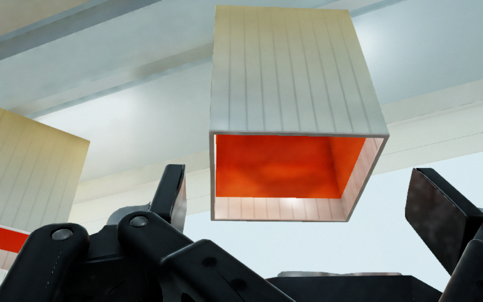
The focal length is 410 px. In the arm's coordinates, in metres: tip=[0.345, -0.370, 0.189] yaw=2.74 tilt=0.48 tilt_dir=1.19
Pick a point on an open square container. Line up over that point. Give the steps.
Open square container: pixel (274, 157)
Spot straight below the gripper: (275, 32)
Offset right in the image ≈ 0.001 m
Offset up in the image ≈ -0.052 m
Image right, in the arm's axes = (cos(yaw), sin(yaw)) = (cos(2.74), sin(2.74)) = (-0.920, 0.391)
Image up, in the arm's axes = (-sin(yaw), cos(yaw)) = (-0.391, -0.920)
Move = offset right × image right + offset up × image up = 0.001 × (-0.920, 0.391) + (-0.052) × (-0.391, -0.920) = (0.019, 0.048) m
Target = tip + move = (0.345, -0.370) + (0.019, 0.048) = (0.364, -0.322) m
Length of the move = √(0.019² + 0.048²) = 0.052 m
Already lined up (within 0.02 m)? 0.052 ≥ 0.02, so no
